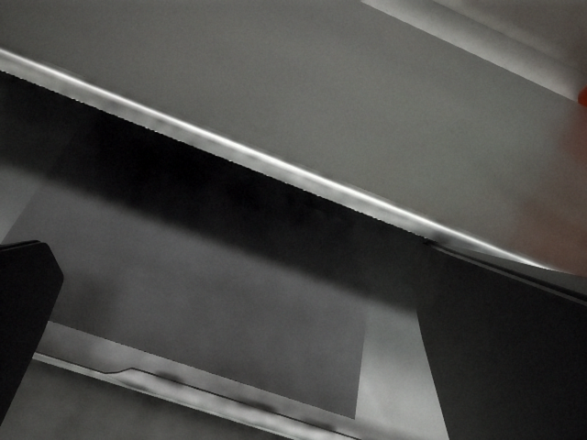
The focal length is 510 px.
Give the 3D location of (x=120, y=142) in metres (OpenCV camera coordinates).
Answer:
(-0.061, -0.027, 0.181)

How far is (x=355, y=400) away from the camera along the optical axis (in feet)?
0.521

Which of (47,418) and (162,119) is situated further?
(47,418)

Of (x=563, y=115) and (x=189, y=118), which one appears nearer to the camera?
(x=189, y=118)

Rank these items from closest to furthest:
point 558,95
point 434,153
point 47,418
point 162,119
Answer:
point 162,119 < point 434,153 < point 47,418 < point 558,95

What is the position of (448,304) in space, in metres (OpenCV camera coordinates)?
(0.025, 0.014, 0.082)

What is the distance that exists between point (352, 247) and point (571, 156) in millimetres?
83

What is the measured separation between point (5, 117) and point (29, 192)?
0.102 ft

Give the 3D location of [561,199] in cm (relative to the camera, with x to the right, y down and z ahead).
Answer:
(6.9, -0.5, 13.2)

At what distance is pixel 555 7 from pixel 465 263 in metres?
0.361

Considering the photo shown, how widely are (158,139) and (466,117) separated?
0.107 m

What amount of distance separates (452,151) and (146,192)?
0.101 metres

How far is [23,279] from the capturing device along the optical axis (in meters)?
0.091

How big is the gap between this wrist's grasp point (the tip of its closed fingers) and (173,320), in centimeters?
5.9

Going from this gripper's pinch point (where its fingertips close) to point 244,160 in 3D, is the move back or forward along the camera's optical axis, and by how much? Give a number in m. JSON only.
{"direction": "back", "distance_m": 0.017}

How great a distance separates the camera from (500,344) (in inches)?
2.49

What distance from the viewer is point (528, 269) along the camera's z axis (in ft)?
0.205

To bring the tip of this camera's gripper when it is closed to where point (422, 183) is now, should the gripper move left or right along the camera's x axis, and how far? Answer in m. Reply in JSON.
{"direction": "right", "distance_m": 0.037}

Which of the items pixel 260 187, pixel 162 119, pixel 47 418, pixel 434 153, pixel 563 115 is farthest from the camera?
pixel 563 115

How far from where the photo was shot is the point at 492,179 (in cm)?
12.3

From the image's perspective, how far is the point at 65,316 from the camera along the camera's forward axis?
0.468 ft

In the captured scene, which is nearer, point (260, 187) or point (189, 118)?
point (189, 118)

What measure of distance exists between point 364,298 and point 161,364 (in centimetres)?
7.3

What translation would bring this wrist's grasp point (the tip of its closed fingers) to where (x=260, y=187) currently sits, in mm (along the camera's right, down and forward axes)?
(-1, -20, 90)

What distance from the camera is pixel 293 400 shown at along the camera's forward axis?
15.3 centimetres

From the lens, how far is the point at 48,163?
16.7 cm

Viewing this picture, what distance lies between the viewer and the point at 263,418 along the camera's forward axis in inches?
5.83
